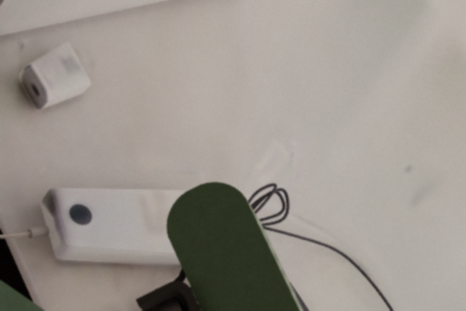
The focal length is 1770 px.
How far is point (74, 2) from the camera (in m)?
1.663
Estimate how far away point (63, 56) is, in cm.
163.7
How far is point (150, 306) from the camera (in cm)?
85.2
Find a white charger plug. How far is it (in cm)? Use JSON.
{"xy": [56, 74], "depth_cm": 162.2}
